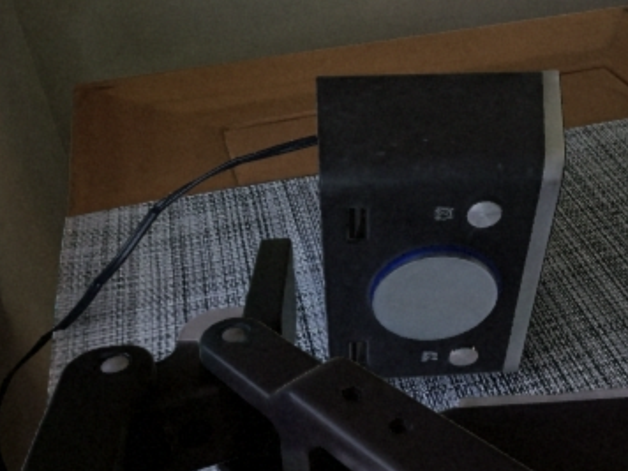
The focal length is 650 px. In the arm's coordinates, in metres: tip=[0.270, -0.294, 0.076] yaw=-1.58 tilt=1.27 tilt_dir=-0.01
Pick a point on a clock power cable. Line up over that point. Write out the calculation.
Clock power cable: pixel (180, 191)
Where the gripper would land: (438, 429)
Error right in the picture ≈ -0.091 m
Error up in the picture ≈ 0.073 m
Picture right, in the arm's axes = (cos(yaw), sin(yaw)) = (cos(-1.58), sin(-1.58)) = (-0.009, -1.000)
Picture up, in the arm's axes = (-sin(yaw), cos(yaw)) = (1.000, -0.009)
Move = error right × picture right + error up × picture up = -0.091 × (-0.009, -1.000) + 0.073 × (1.000, -0.009) = (0.074, 0.090) m
Target = tip + move = (0.270, -0.294) + (0.074, 0.090) = (0.344, -0.204) m
Distance to move = √(0.074² + 0.090²) = 0.117 m
Already lined up (within 0.02 m)? 0.117 ≥ 0.02, so no
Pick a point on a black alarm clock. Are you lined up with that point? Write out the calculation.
Black alarm clock: pixel (404, 265)
Where the gripper would land: (438, 429)
Error right in the picture ≈ -0.012 m
Error up in the picture ≈ 0.014 m
Picture right, in the arm's axes = (cos(yaw), sin(yaw)) = (cos(-1.58), sin(-1.58)) = (-0.009, -1.000)
Picture up, in the arm's axes = (-sin(yaw), cos(yaw)) = (1.000, -0.009)
Move = error right × picture right + error up × picture up = -0.012 × (-0.009, -1.000) + 0.014 × (1.000, -0.009) = (0.014, 0.012) m
Target = tip + move = (0.270, -0.294) + (0.014, 0.012) = (0.284, -0.282) m
Distance to move = √(0.014² + 0.012²) = 0.018 m
Lined up (within 0.02 m)? 0.018 < 0.02, so yes
